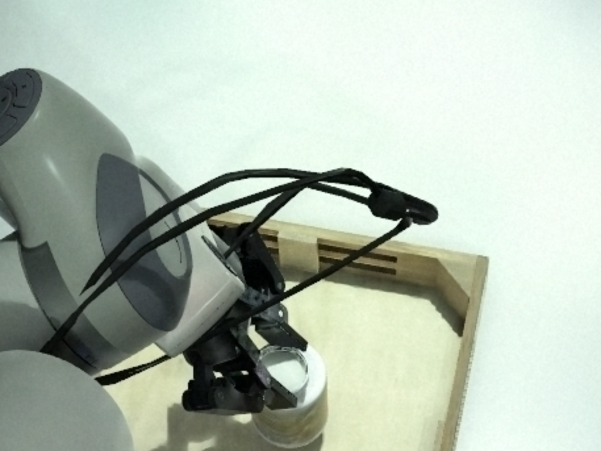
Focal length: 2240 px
Depth of the spot at pixel x=434, y=214 from the viewer? Answer in cm. A rough figure will do. ~129 centimeters
Which sits in front relative to the camera, the spot at pixel x=226, y=1 or the spot at pixel x=37, y=401? The spot at pixel x=37, y=401
How far would I have to move to get from the spot at pixel x=434, y=214 to the spot at pixel x=226, y=1 in a straight line? Answer in cm. A rough figure will do. ~59 centimeters
The spot at pixel x=253, y=362: more than 310 centimeters from the lens or not? Reply YES or NO. NO
Is it more than 300 centimeters from the camera to the spot at pixel x=360, y=301? Reply YES or NO. NO
Tell me the distance from the camera to the spot at pixel x=122, y=334. Answer in cm. A rough figure will do. ~126 centimeters
